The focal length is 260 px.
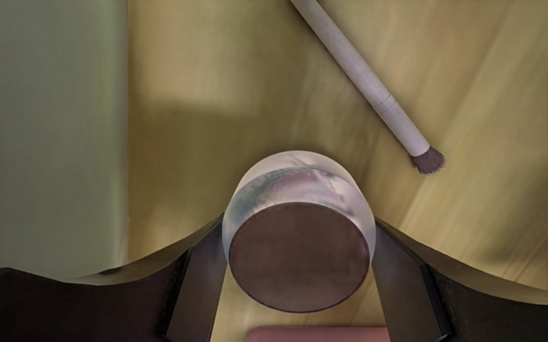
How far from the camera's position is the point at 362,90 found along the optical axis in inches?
5.29

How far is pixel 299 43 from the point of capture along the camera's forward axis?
5.31 inches

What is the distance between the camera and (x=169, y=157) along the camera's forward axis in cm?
16.4

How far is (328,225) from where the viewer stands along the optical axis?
0.102 metres

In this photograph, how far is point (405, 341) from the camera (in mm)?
94

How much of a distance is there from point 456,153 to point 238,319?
0.208 metres

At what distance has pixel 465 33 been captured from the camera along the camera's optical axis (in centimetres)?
12.9

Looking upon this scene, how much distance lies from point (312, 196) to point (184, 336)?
0.218 feet

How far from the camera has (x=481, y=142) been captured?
0.151m

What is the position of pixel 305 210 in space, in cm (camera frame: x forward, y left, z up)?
(10.1, -1.2, -1.5)

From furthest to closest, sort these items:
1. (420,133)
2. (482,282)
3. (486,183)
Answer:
(486,183) → (420,133) → (482,282)

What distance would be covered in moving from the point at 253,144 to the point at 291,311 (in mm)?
93

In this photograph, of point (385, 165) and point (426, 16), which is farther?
point (385, 165)

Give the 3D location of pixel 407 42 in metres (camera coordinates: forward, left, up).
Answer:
(0.132, -0.069, 0.066)

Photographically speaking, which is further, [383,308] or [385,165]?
[385,165]

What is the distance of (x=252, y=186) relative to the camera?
0.114 metres

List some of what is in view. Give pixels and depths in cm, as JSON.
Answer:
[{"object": "makeup brush", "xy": [309, 10], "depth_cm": 12.1}]

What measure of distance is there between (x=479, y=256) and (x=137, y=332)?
0.708 feet
